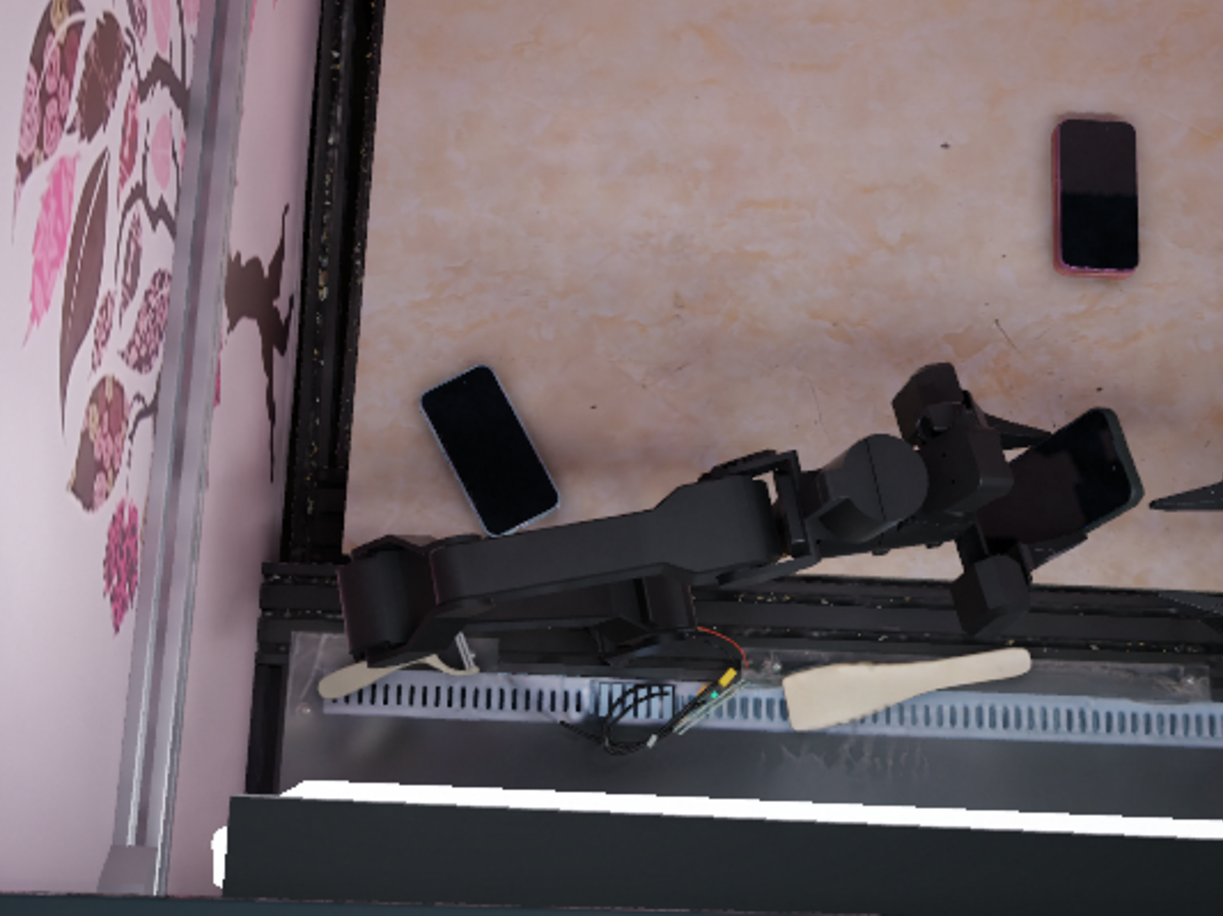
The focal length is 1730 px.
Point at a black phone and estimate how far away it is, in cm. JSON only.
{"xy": [473, 441], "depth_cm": 153.2}
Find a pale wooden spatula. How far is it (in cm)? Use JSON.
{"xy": [824, 701], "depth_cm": 147.9}
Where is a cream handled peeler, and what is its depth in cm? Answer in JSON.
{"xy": [340, 680], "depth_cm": 147.7}
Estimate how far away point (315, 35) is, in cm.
170.5
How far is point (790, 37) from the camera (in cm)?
164.3
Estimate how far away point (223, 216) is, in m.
1.128
